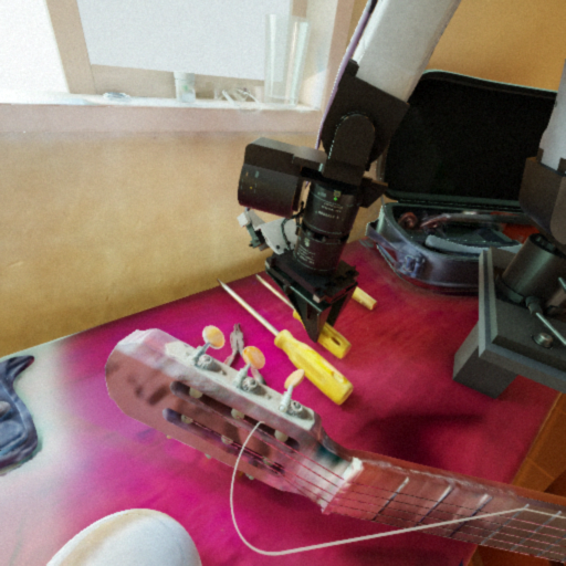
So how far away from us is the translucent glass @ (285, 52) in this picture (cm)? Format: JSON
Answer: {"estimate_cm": 44.3}
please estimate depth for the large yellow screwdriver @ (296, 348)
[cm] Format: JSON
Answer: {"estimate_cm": 37.6}
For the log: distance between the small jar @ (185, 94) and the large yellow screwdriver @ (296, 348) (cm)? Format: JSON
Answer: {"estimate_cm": 37.0}
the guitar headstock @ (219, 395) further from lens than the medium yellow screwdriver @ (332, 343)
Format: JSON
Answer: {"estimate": false}
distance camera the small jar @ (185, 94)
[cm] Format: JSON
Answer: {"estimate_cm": 40.5}
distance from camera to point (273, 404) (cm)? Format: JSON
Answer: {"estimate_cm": 20.4}
